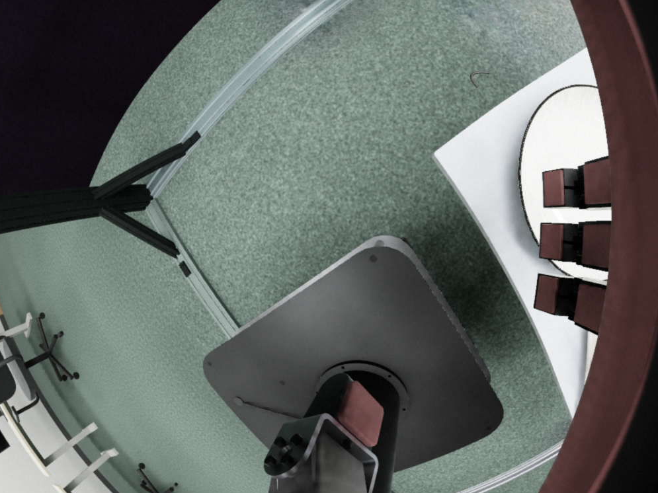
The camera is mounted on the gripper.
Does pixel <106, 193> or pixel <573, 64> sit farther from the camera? The farther one is pixel <106, 193>.
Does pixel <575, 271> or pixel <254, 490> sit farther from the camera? The farther one is pixel <254, 490>.
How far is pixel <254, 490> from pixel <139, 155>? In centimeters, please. approx 192.5 cm
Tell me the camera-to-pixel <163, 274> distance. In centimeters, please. Around 116.8 cm.
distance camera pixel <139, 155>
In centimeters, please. 109.8 cm, roughly.
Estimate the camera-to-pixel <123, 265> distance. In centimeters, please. Maybe 123.4 cm.
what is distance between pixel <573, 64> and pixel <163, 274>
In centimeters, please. They're about 140.8 cm apart.
